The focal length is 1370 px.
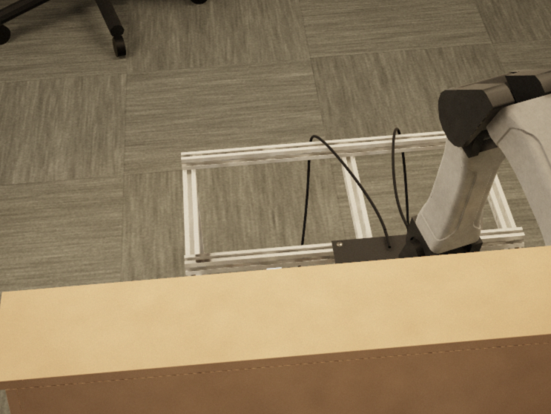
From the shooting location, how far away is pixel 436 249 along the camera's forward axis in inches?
63.75

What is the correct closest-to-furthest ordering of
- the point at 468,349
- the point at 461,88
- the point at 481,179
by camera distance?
the point at 468,349 < the point at 461,88 < the point at 481,179

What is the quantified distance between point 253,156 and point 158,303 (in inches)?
36.55

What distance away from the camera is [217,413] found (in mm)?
1100

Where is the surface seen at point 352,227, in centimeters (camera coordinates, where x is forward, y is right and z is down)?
(308.1, 17.4, 4.6)

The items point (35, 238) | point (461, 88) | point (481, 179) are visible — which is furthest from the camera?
point (35, 238)

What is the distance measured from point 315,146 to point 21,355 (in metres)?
1.019

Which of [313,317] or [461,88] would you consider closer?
[313,317]

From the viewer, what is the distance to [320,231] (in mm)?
3076

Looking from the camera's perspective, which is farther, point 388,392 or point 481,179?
point 481,179

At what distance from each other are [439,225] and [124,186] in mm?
1750

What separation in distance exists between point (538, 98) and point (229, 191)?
1884 mm

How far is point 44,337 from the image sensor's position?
1104mm

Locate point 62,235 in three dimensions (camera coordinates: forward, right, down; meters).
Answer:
(3.111, -0.484, 0.065)

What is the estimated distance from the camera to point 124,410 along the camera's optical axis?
109.0cm

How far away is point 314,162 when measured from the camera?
130.15 inches

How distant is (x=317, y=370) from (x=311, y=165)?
2225mm

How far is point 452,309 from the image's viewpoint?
3.631 ft

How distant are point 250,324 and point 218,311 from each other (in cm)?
3.2

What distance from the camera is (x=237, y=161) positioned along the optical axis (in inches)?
80.83

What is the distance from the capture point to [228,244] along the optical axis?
3052 millimetres

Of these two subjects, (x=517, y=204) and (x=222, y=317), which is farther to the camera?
(x=517, y=204)

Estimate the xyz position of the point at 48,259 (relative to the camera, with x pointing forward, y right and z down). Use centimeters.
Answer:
(304.0, -50.5, 11.6)
